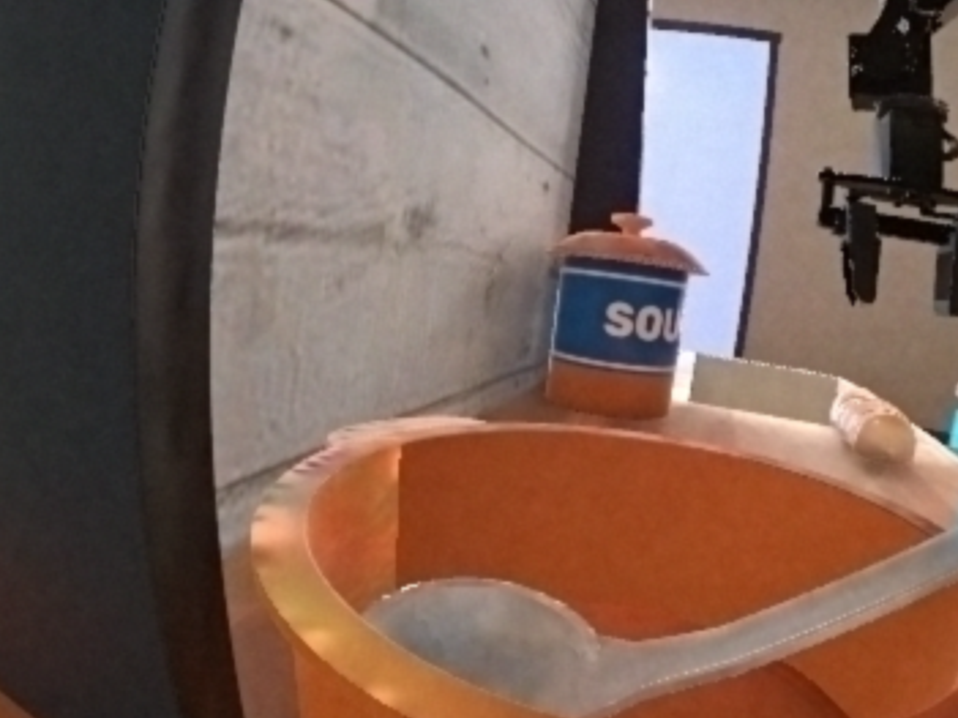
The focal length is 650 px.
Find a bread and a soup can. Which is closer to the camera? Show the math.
Bread: pixel (888, 432), depth ≈ 26.5 cm
Soup can: pixel (618, 353), depth ≈ 29.8 cm
Comparison: 26.5 < 29.8
Closer: bread
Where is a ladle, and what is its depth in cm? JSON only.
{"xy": [514, 653], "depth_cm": 8.8}
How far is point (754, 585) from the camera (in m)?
0.11
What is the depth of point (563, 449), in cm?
11.2
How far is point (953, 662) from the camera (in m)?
0.06
